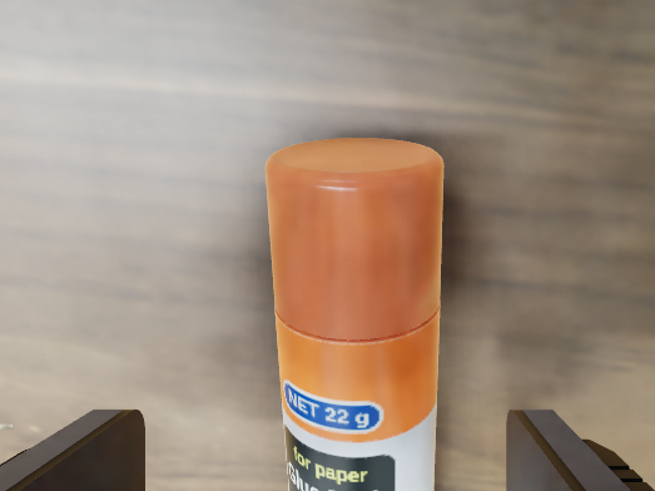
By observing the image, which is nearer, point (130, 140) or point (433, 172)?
point (433, 172)

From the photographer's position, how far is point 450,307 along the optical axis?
0.11m

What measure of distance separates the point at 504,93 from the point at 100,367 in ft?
0.32

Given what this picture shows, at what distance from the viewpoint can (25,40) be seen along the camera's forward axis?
10.0cm

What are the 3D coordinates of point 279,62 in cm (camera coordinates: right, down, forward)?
(-0.8, -3.1, 9.7)

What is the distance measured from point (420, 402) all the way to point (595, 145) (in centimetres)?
5.4

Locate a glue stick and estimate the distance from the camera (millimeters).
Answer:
[337, 420], 89 millimeters

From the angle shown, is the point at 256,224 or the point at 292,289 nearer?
the point at 292,289

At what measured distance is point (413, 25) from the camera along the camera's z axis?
0.09 meters

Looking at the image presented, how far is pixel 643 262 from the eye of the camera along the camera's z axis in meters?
0.10

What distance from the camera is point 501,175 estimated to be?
0.10 meters

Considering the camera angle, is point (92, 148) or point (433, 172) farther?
point (92, 148)

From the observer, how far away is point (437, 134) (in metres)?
0.10

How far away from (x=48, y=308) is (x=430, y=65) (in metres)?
0.09

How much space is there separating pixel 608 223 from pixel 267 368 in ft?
0.24

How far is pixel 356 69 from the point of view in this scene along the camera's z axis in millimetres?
96

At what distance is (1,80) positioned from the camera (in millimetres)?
103

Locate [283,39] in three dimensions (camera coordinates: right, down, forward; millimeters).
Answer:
(-7, -34, 95)
